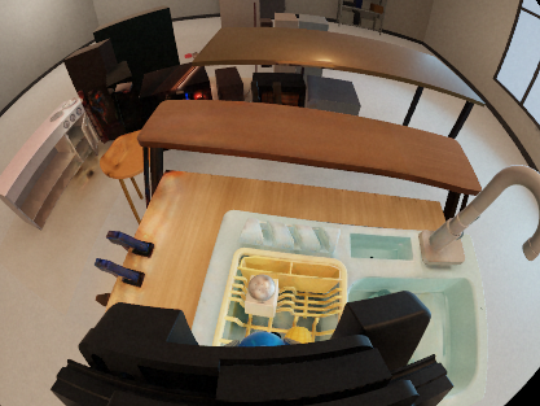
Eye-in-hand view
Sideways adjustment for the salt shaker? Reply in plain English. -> Around 5 millimeters to the right.
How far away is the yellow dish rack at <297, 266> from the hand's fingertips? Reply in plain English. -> I'd put it at 128 millimeters.
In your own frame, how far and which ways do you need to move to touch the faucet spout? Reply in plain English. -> 233 millimeters to the right, 115 millimeters up and 17 millimeters forward to reach the faucet spout.
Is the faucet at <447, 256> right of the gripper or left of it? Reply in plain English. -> Right for the faucet at <447, 256>.
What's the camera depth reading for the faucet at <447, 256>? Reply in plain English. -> Looks like 228 millimeters.
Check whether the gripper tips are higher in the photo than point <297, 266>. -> No.
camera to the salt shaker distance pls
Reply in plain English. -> Somewhere near 192 millimeters.
